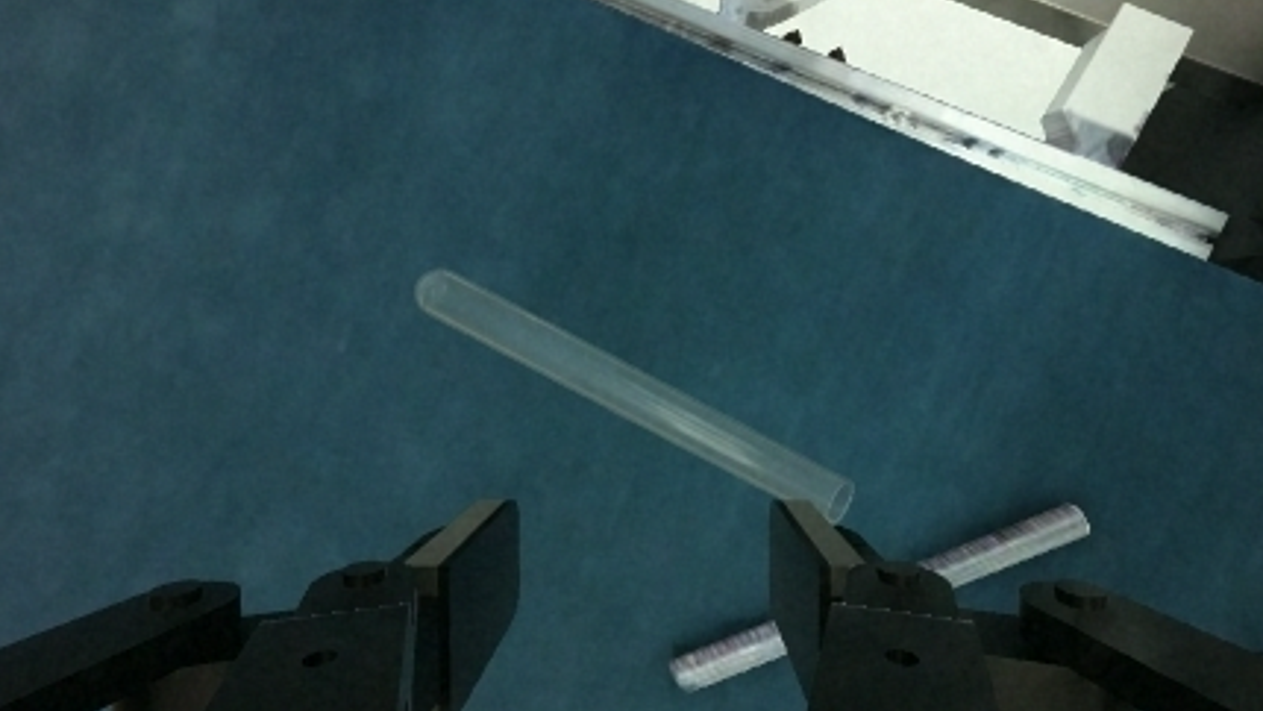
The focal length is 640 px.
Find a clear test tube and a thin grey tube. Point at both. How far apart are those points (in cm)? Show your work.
Clear test tube: at (638, 406), depth ≈ 25.8 cm
Thin grey tube: at (1055, 521), depth ≈ 26.8 cm
Offset across the image ≈ 18.2 cm
Depth offset = 26.8 - 25.8 = 1.0 cm
Straight-line distance = √(offset across the image² + depth offset²) = √(18.2² + 1.0²) = 18.2 cm
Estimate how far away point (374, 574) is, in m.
0.076
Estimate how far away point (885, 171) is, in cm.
27.8
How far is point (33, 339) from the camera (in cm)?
27.9
